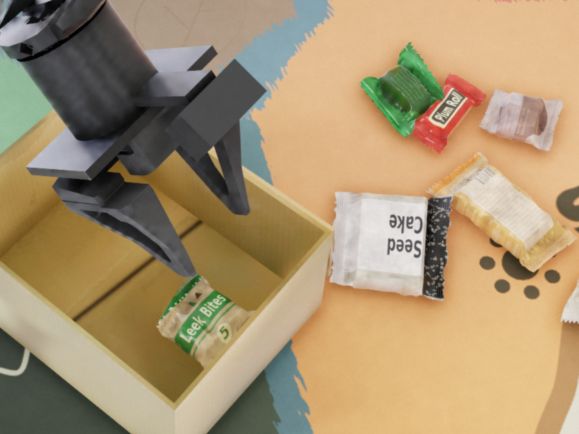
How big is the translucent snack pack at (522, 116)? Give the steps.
Physical size ≈ 5.0 cm
Edges: (487, 106), (555, 126)
Apparent size = sqrt((555 - 487)^2 + (126 - 106)^2) = 71 px
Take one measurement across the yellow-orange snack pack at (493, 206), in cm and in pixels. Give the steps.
Physical size ≈ 8.9 cm
Edges: (453, 172), (552, 257)
Apparent size = sqrt((552 - 453)^2 + (257 - 172)^2) = 130 px
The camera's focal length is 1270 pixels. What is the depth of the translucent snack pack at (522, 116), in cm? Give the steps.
Depth = focal length * physical size / apparent size = 1270 * 5.0 / 71 = 89.4 cm
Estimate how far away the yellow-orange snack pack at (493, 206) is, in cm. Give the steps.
Depth = focal length * physical size / apparent size = 1270 * 8.9 / 130 = 86.9 cm
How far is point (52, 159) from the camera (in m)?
0.678
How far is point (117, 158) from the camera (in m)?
0.702
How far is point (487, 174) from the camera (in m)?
0.866
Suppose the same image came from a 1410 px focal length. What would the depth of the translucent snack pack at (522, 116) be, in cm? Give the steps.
Depth = focal length * physical size / apparent size = 1410 * 5.0 / 71 = 99.3 cm
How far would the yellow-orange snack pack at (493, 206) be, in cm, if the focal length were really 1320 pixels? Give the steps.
Depth = focal length * physical size / apparent size = 1320 * 8.9 / 130 = 90.4 cm
